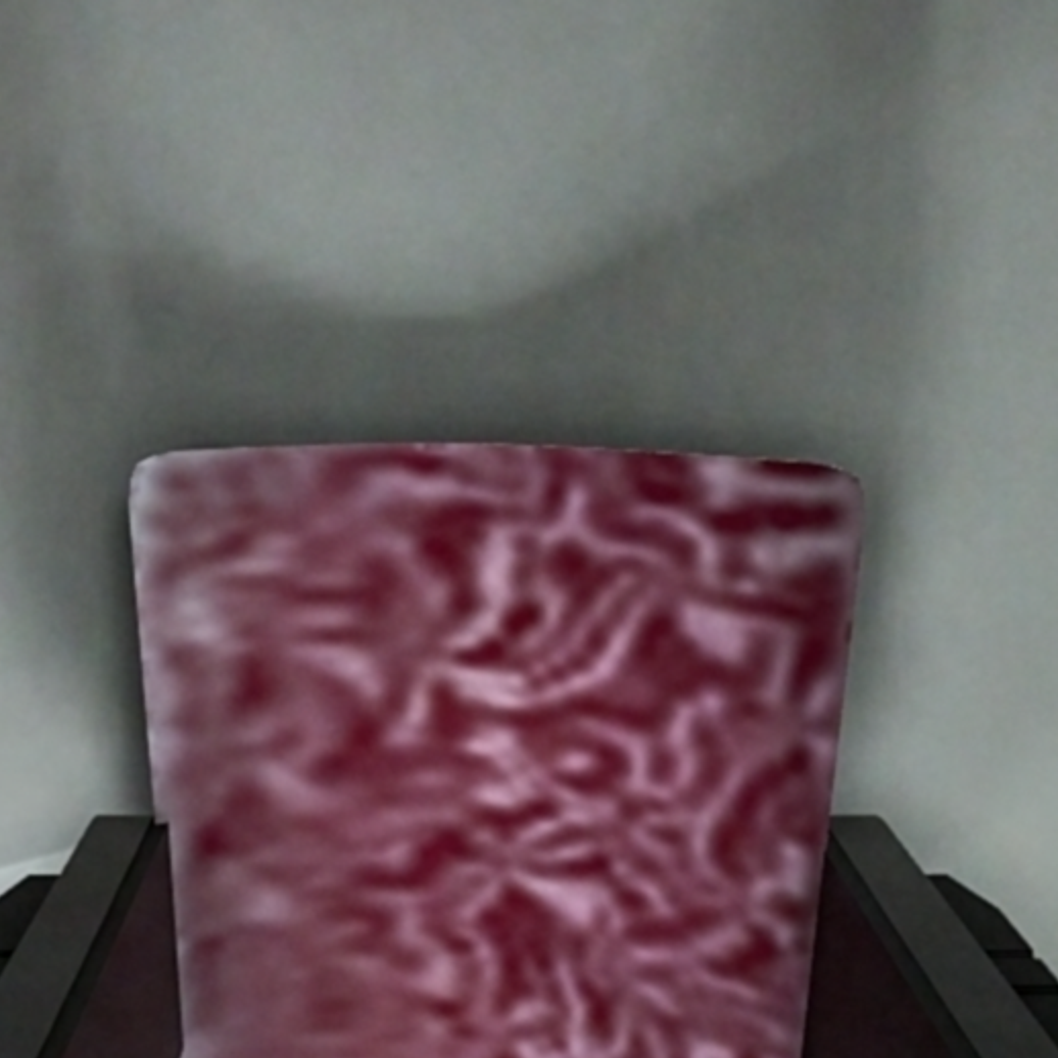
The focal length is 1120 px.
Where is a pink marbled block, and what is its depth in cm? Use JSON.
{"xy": [413, 1020], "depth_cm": 10.6}
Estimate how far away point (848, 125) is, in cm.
8.8
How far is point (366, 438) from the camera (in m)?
0.096
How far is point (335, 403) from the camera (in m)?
0.095
